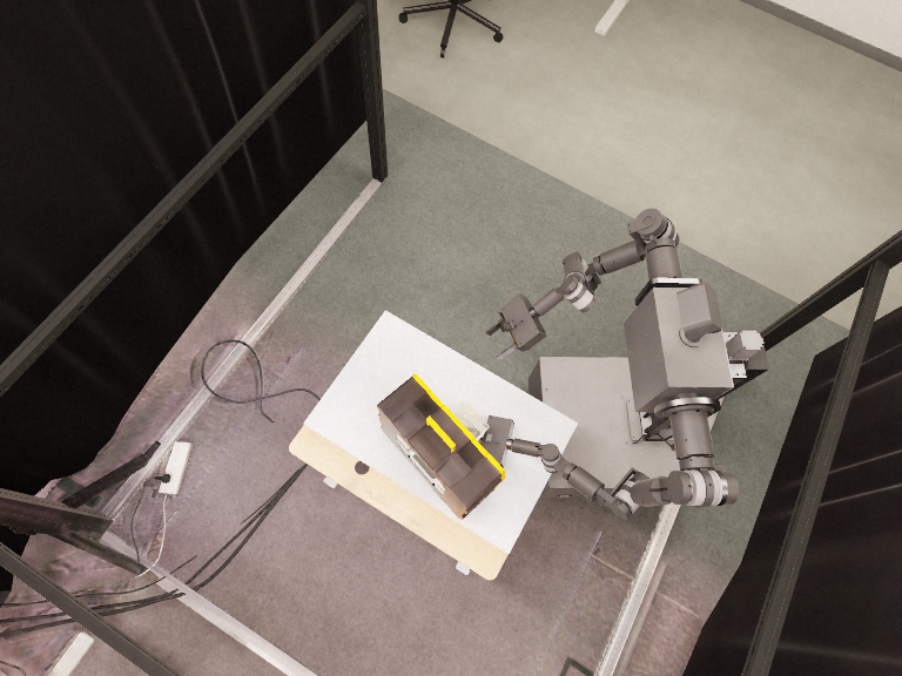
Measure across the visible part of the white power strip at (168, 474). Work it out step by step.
Physical size ≈ 21.6 cm
Edges: (163, 493), (179, 442)
Apparent size = √((179 - 163)² + (493 - 442)²) = 53 px
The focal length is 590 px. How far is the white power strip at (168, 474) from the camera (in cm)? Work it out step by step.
Distance = focal length · physical size / apparent size = 590 · 21.6 / 53 = 240.5 cm
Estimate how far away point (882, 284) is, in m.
1.832
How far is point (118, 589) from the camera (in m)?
2.350
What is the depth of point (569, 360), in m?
2.483
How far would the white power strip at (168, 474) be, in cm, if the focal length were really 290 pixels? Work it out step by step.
Distance = focal length · physical size / apparent size = 290 · 21.6 / 53 = 118.2 cm
